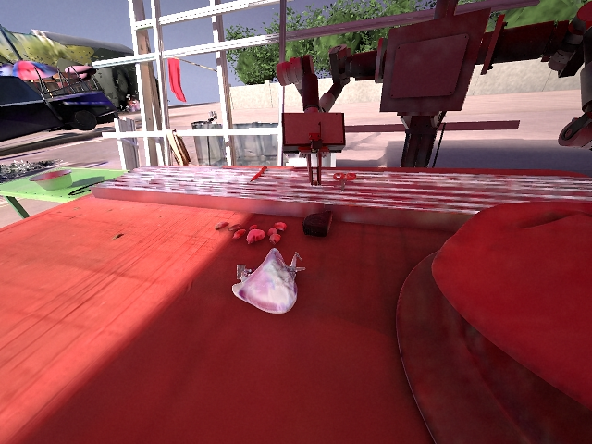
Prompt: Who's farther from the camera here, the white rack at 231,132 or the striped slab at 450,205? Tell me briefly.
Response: Looks like the white rack.

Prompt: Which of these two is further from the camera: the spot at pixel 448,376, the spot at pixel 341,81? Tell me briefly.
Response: The spot at pixel 341,81 is the more distant one.

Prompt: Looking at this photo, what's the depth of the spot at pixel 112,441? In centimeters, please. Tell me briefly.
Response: Its depth is about 21.3 centimeters.

